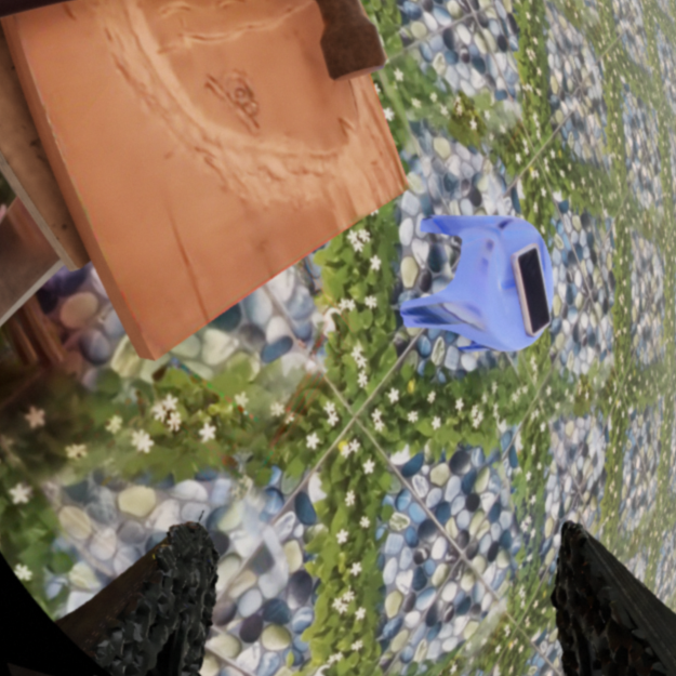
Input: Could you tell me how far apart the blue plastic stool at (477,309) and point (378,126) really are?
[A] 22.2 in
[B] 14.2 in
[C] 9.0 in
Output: [A] 22.2 in
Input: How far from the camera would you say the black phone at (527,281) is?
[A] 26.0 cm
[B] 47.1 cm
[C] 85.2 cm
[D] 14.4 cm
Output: [C] 85.2 cm
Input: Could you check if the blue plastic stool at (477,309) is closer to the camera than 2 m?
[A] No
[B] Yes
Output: [B] Yes
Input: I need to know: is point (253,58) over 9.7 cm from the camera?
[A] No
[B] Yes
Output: [B] Yes
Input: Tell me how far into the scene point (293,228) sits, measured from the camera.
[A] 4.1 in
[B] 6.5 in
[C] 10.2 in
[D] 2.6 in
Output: [C] 10.2 in
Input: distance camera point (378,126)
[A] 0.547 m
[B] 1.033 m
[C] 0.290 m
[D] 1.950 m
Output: [C] 0.290 m
